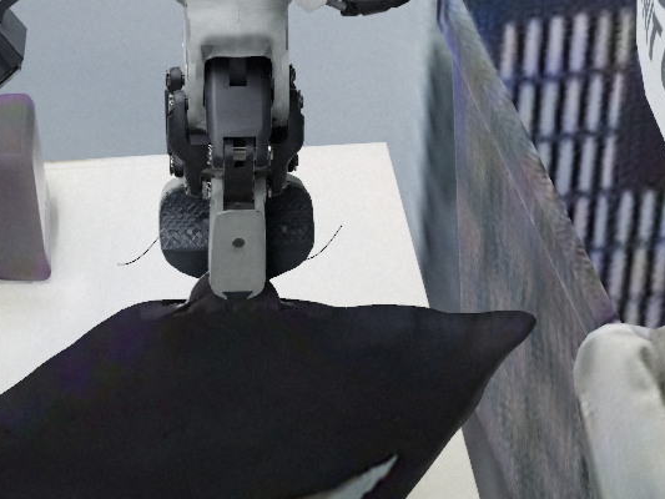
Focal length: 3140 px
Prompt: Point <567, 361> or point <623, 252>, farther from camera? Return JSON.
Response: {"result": "point <623, 252>"}

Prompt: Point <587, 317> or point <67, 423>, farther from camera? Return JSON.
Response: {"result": "point <587, 317>"}

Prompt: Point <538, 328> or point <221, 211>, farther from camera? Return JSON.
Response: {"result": "point <538, 328>"}

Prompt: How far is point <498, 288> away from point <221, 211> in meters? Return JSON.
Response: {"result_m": 1.27}

